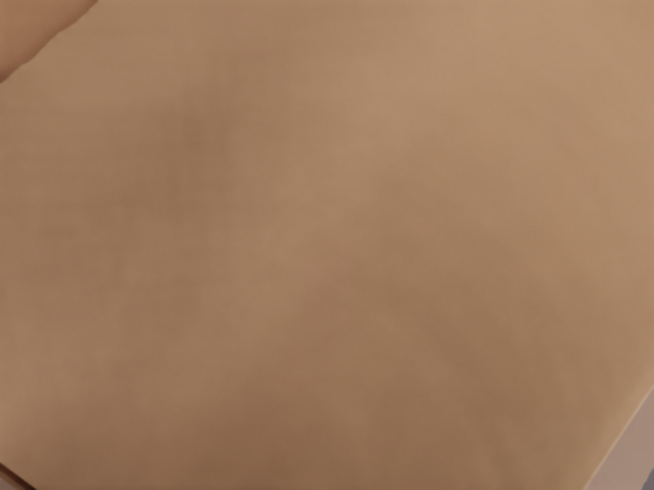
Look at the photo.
Measured in 3D, the distance from the spot at (22, 486) to the spot at (368, 338) is 2.2 in.
Measured in 3D, the distance from the spot at (174, 101) to the spot at (63, 309) is 1.3 in.
Measured in 3D, the distance from the spot at (313, 231) to the spot at (515, 209) is 1.5 in.
